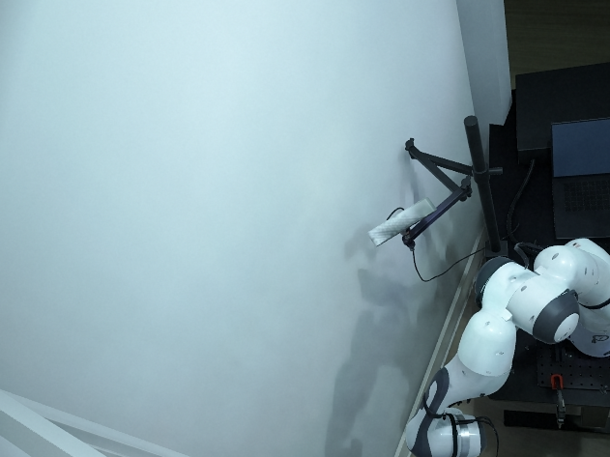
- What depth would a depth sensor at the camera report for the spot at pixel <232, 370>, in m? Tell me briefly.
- 1.17 meters from the camera.
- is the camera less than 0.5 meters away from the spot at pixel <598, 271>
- no
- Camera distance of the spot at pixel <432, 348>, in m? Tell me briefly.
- That's 2.42 meters.
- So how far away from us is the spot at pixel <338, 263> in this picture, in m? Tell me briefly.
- It's about 1.47 meters away.
